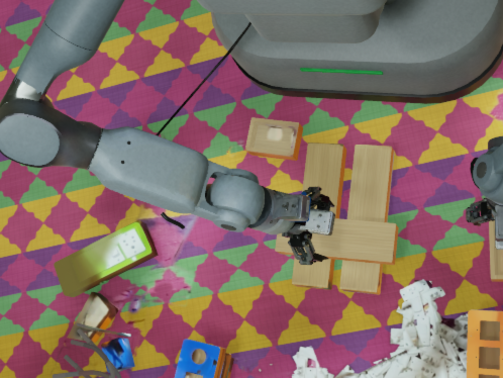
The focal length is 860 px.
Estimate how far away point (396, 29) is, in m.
1.560
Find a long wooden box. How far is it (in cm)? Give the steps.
Location: (380, 158)
Opposite edges: (351, 181), (390, 184)
Apparent span = sqrt((390 - 351)^2 + (184 - 181)^2) = 39 px
Real span: about 8.0 cm
Depth = focal length * real span / apparent span = 860 * 8.0 / 39 = 176.4 cm
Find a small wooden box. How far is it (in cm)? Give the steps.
Location: (290, 132)
Opposite edges: (247, 135), (300, 142)
Apparent span = sqrt((300 - 247)^2 + (142 - 135)^2) = 53 px
Real span: about 11.6 cm
Depth = focal length * real span / apparent span = 860 * 11.6 / 53 = 188.2 cm
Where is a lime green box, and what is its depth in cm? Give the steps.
Location: (140, 249)
Opposite edges: (59, 281), (151, 236)
Apparent span = sqrt((151 - 59)^2 + (281 - 236)^2) = 102 px
Real span: about 23.0 cm
Depth = focal length * real span / apparent span = 860 * 23.0 / 102 = 193.9 cm
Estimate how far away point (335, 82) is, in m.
1.693
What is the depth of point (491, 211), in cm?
153.9
